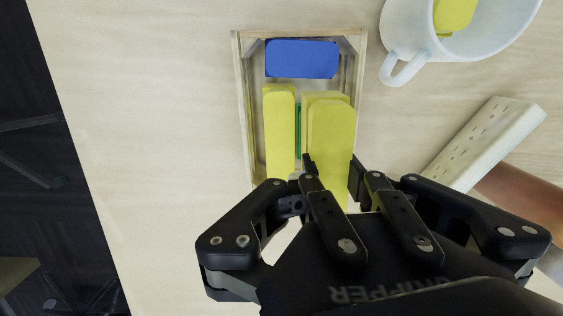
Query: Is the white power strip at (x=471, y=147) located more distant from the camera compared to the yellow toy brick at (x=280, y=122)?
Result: Yes.
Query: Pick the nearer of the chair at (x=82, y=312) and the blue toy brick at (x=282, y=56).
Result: Should be the blue toy brick.
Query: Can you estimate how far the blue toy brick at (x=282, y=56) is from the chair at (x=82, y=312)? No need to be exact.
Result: Roughly 190 cm in a straight line.
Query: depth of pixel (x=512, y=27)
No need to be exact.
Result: Somewhere near 16 cm.
